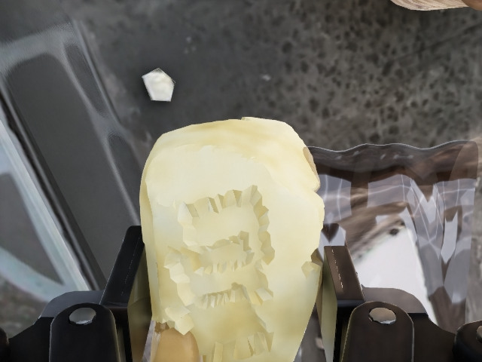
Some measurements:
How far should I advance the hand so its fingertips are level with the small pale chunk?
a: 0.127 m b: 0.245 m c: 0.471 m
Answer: b
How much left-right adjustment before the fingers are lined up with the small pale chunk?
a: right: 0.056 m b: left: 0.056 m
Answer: b
